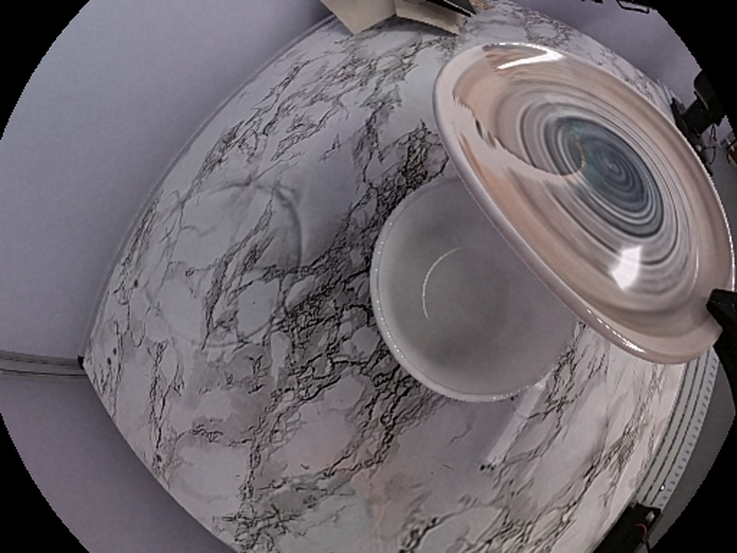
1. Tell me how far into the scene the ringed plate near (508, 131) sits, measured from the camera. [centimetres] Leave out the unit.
10.1
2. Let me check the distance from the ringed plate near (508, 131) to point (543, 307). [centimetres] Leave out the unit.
10.5
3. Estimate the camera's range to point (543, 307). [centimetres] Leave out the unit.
14.2
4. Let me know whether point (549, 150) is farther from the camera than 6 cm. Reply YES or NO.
YES
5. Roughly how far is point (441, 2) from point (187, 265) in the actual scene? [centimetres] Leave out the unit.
51.3
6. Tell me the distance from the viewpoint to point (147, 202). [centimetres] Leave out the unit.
29.4
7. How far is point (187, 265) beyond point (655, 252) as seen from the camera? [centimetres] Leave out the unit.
16.8
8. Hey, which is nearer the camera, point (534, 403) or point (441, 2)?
point (534, 403)
